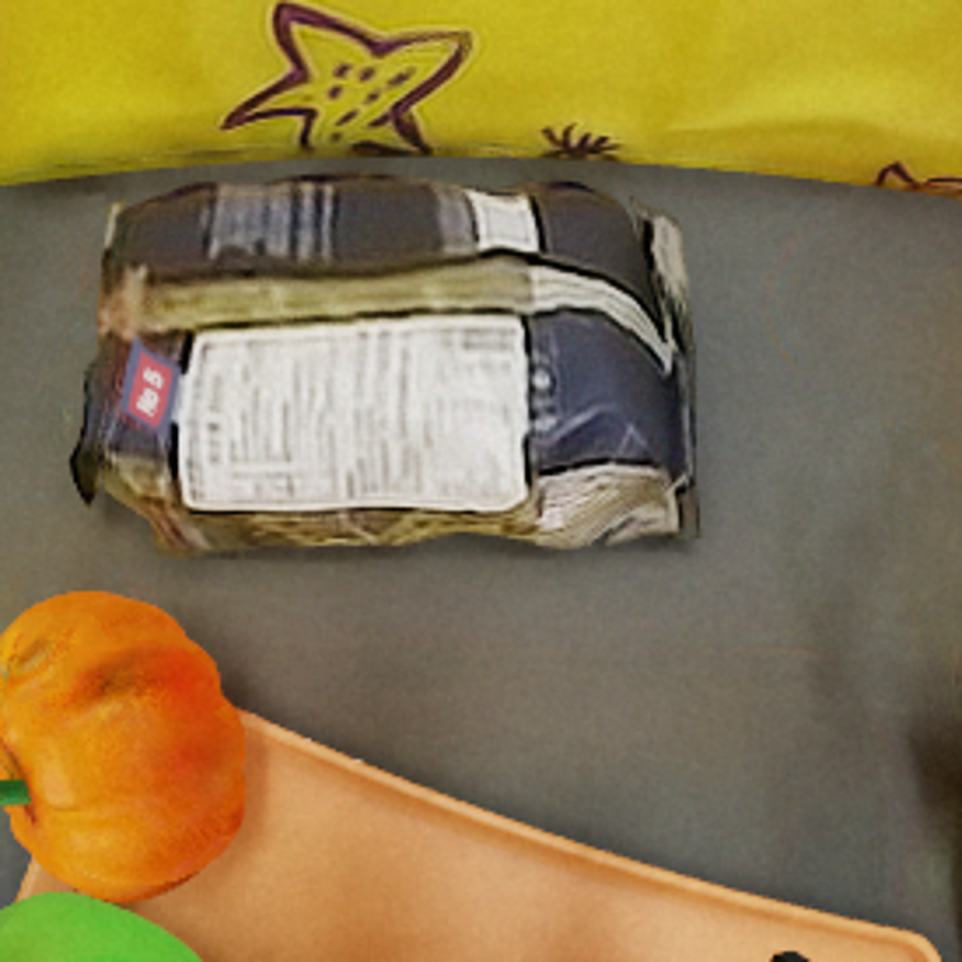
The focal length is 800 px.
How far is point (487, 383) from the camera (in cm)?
23.2
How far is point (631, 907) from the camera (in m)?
0.221
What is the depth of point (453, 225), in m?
0.254
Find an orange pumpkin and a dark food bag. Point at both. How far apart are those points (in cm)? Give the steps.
Orange pumpkin: pixel (131, 743), depth ~ 16.2 cm
Dark food bag: pixel (215, 365), depth ~ 22.8 cm
Offset across the image ~ 9.1 cm
Depth offset = 22.8 - 16.2 = 6.6 cm
Straight-line distance = sqrt(offset across the image**2 + depth offset**2) = sqrt(9.1**2 + 6.6**2) = 11.2 cm
